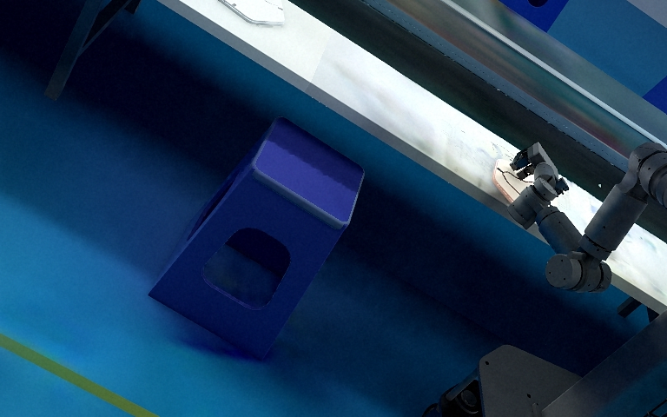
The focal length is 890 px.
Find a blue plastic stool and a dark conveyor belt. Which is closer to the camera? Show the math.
Blue plastic stool: at (287, 237), depth ≈ 231.1 cm
Dark conveyor belt: at (373, 41), depth ≈ 263.9 cm
Comparison: 231.1 < 263.9
Answer: blue plastic stool
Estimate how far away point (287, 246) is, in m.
2.324
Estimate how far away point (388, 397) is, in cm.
271.2
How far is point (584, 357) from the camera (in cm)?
344.3
